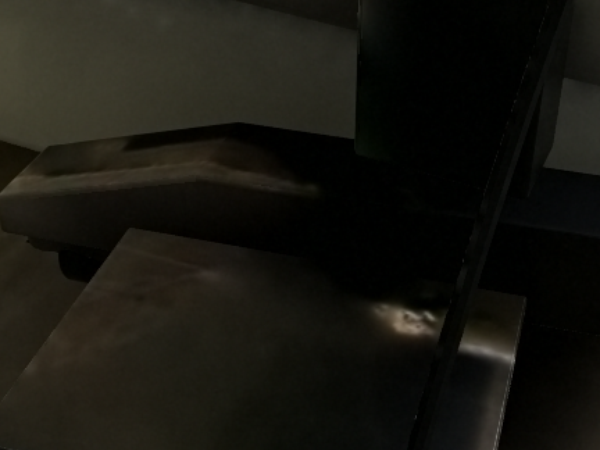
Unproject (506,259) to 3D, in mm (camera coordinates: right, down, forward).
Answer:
(130, 22, 696)

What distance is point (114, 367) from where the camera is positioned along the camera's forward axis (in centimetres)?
63.2

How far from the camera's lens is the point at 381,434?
23.17 inches

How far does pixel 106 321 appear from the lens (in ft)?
2.19

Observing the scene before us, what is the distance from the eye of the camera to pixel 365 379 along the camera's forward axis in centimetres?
62.5

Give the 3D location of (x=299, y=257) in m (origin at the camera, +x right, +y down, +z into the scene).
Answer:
(0.000, 0.022, 0.726)

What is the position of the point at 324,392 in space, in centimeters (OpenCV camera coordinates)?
(1.4, 9.4, 61.6)

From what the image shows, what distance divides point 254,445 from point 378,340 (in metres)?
0.11

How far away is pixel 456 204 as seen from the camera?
701 mm

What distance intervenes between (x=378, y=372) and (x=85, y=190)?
25.4cm

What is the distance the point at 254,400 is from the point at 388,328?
0.335 feet

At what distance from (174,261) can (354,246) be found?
0.12 meters

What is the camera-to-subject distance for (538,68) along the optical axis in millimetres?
394

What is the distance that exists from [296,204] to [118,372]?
16.7cm

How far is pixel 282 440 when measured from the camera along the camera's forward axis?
583 mm

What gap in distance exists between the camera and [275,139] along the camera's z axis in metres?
0.76

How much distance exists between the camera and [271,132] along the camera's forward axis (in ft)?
2.52
